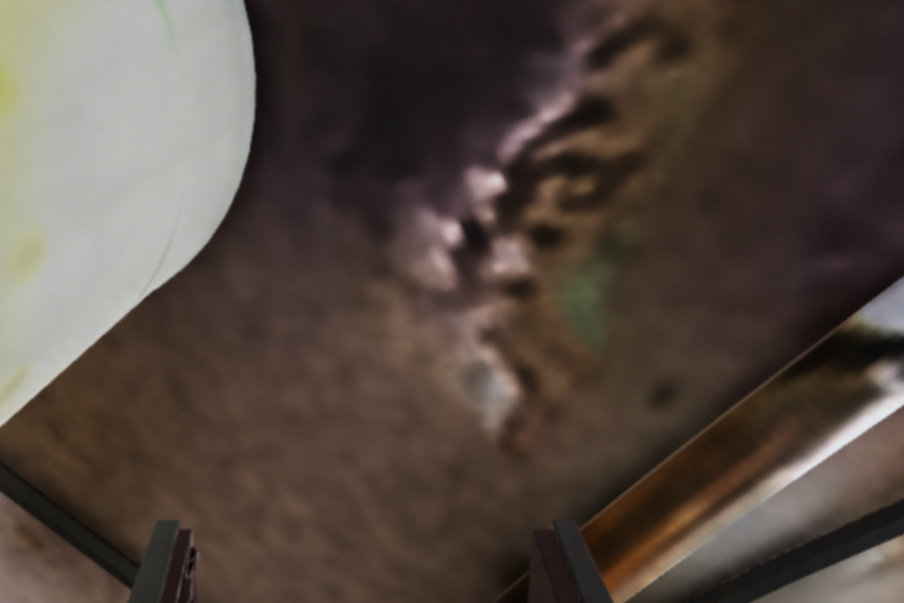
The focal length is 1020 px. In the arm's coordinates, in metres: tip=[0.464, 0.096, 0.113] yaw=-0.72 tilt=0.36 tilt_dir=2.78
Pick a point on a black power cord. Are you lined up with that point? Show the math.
Black power cord: at (742, 591)
Going straight down, the gripper lands at: (510, 258)
Error right in the picture ≈ 0.068 m
Error up in the picture ≈ -0.080 m
Picture right, in the arm's axes = (cos(yaw), sin(yaw)) = (cos(-0.72), sin(-0.72)) = (0.752, -0.659)
Picture up, in the arm's axes = (-sin(yaw), cos(yaw)) = (0.659, 0.752)
Move = error right × picture right + error up × picture up = 0.068 × (0.752, -0.659) + (-0.080) × (0.659, 0.752) = (-0.002, -0.105) m
Target = tip + move = (0.464, 0.096) + (-0.002, -0.105) = (0.462, -0.009) m
Distance to move = √((-0.002)² + (-0.105)²) = 0.105 m
Lined up (within 0.02 m)? 0.105 ≥ 0.02, so no
